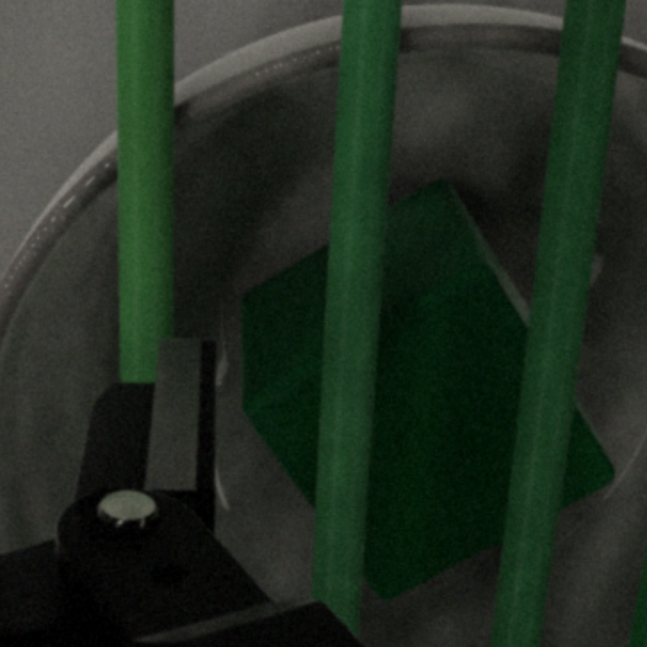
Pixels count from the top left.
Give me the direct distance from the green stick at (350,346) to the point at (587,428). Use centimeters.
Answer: In the real scene, the green stick at (350,346) and the point at (587,428) are separated by 6.2 cm, point to point.
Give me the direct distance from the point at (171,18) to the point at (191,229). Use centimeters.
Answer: In the real scene, the point at (171,18) and the point at (191,229) are separated by 9.2 cm, point to point.
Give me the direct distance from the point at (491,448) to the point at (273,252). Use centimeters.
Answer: In the real scene, the point at (491,448) and the point at (273,252) are separated by 6.6 cm, point to point.
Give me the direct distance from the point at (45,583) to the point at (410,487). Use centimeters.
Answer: In the real scene, the point at (45,583) and the point at (410,487) are separated by 13.3 cm, point to point.
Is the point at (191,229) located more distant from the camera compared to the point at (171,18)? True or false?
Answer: true
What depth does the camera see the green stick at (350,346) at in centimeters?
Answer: The green stick at (350,346) has a depth from the camera of 19.9 cm.
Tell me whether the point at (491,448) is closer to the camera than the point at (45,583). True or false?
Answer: false
